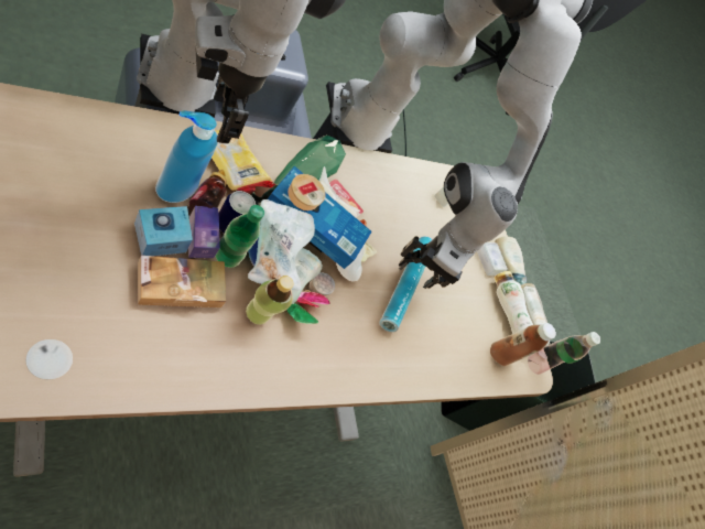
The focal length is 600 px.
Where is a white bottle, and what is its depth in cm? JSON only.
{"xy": [520, 319], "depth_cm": 153.1}
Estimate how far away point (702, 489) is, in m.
1.301
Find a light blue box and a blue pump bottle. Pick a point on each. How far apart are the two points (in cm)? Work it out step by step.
Light blue box: pixel (160, 240), depth ≈ 115.9 cm
Blue pump bottle: pixel (174, 190), depth ≈ 122.1 cm
Difference in the image plane ≈ 10.7 cm
Depth difference = 122.1 − 115.9 = 6.2 cm
Distance = √(difference in the image plane² + depth difference²) = √(10.7² + 6.2²) = 12.4 cm
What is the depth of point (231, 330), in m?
1.204
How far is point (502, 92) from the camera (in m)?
1.132
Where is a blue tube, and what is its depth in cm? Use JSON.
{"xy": [387, 322], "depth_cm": 138.5}
